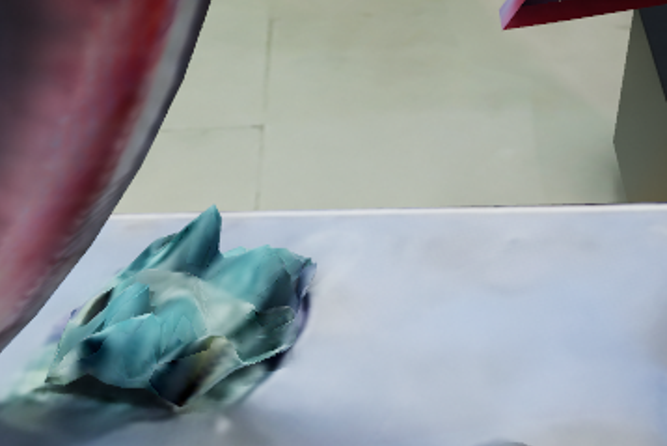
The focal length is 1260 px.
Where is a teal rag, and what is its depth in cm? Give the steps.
Location: (231, 299)
Endpoints: (89, 374), (290, 251)
Size in pixels = √((290 − 89)² + (374 − 251)²) = 236 px
True size ≈ 11.6 cm
Distance = focal length × true size / size in pixels = 1260 × 11.6 / 236 = 61.9 cm
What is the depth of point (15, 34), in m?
0.358
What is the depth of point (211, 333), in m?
0.571
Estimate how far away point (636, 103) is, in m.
1.502
